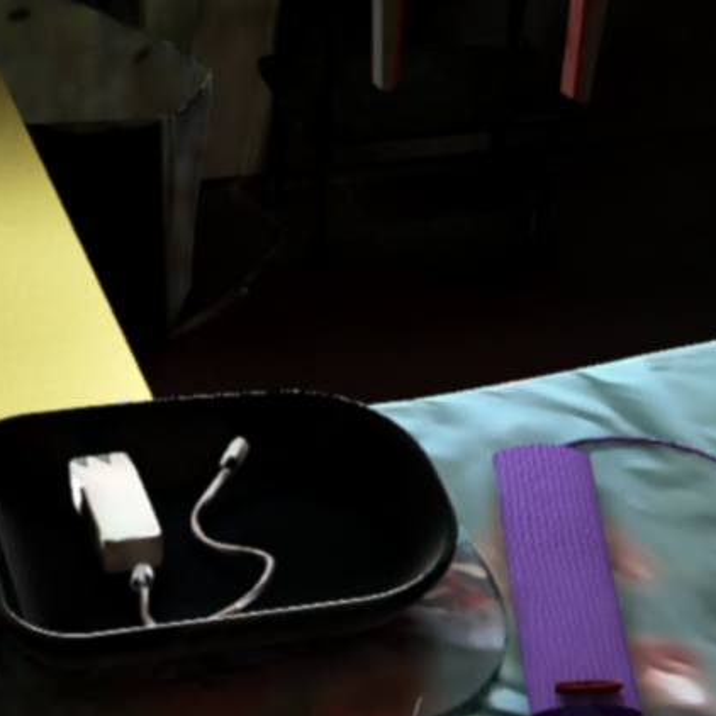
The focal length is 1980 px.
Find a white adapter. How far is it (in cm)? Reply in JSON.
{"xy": [95, 492], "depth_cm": 103.1}
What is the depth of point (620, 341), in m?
1.939
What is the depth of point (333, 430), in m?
1.114
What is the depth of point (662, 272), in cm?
204.9
